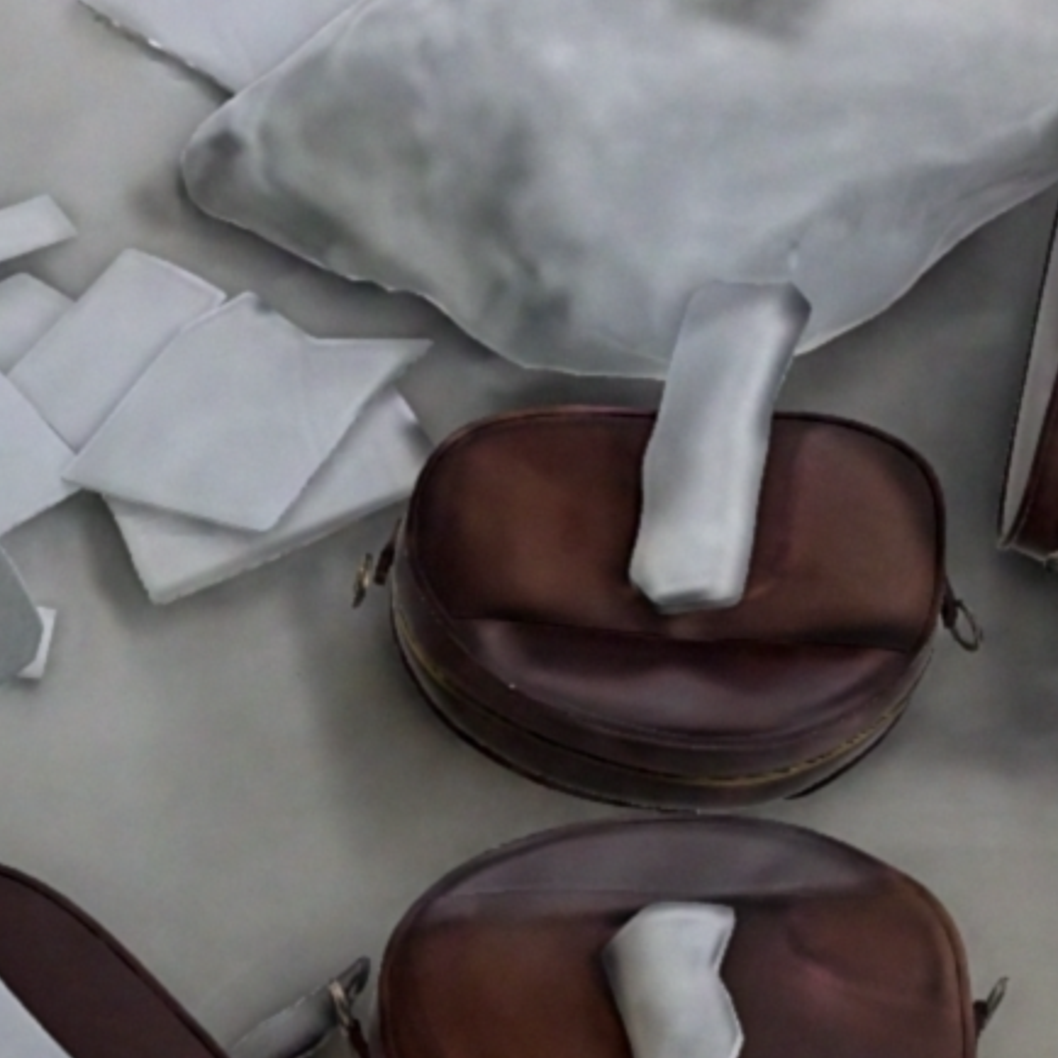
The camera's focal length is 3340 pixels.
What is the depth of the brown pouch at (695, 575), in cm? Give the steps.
Physical size ~ 22.6 cm
Edge pixels: (444, 723), (913, 448)
Size in the image = sqrt((913 - 444)**2 + (723 - 448)**2) = 544 px
Depth = focal length * physical size / size in the image = 3340 * 22.6 / 544 = 138.8 cm
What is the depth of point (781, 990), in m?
1.251
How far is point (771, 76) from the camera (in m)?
1.443
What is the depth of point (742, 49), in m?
1.442
